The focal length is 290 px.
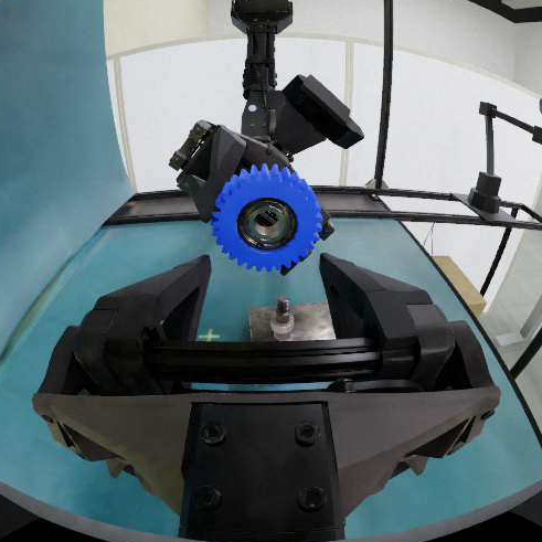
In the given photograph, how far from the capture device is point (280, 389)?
0.288 m

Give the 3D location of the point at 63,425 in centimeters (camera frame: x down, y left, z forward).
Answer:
(4.6, 6.1, 6.1)

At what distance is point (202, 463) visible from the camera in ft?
0.143

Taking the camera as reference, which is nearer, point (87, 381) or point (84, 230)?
point (87, 381)

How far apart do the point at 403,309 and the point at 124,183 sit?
32.64 inches

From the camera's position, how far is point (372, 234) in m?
0.573

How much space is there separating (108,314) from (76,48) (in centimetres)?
72.8

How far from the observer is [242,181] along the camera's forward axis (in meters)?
0.144

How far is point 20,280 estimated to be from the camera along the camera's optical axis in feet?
1.176

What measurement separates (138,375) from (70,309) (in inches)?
16.29

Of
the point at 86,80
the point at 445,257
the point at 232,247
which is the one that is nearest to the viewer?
the point at 232,247

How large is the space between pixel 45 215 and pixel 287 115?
0.496 m

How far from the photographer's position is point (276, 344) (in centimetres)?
8.7

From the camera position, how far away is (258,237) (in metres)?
0.169

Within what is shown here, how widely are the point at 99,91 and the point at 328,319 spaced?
0.762 meters

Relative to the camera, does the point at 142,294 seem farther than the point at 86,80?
No

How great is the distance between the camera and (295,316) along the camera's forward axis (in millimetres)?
344

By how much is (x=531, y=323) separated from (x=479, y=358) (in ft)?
5.536

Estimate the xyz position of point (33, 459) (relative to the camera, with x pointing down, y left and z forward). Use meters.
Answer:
(0.203, 0.252, 0.182)

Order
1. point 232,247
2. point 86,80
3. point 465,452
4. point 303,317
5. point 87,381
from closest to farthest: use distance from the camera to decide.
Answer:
point 87,381, point 232,247, point 465,452, point 303,317, point 86,80

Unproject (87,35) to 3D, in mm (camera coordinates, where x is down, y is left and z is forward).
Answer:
(-573, 448, 426)

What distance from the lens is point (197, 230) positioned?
0.594 m

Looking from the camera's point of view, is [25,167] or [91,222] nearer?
[25,167]
